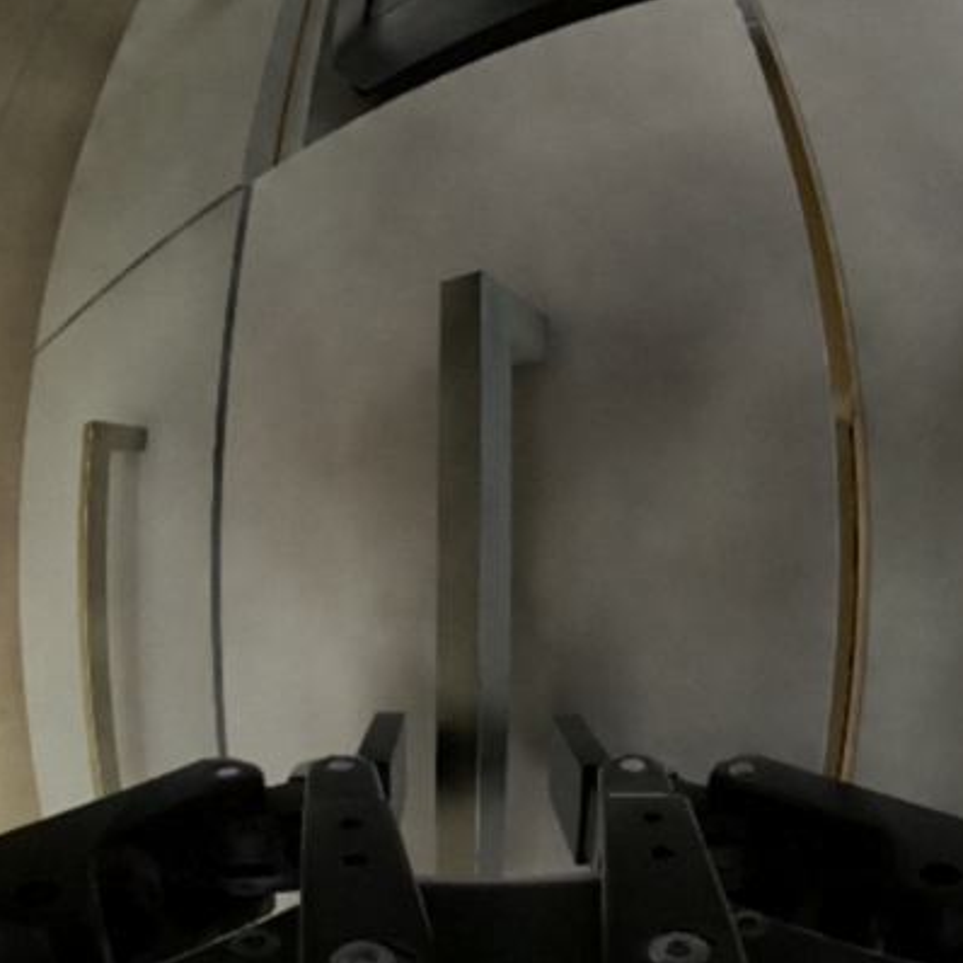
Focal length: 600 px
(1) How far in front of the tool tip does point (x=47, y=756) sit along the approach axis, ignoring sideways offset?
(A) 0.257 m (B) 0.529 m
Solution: (A) 0.257 m
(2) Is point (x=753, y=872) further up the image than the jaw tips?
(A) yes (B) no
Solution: (B) no
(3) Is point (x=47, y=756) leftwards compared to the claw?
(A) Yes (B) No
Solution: (A) Yes
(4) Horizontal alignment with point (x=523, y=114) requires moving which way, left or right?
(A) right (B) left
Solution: (A) right
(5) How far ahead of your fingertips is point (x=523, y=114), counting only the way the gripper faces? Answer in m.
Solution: 0.013 m
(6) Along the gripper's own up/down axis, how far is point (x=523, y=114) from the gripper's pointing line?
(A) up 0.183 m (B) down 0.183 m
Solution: (A) up 0.183 m
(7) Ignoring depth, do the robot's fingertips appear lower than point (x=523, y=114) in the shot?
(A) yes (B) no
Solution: (A) yes
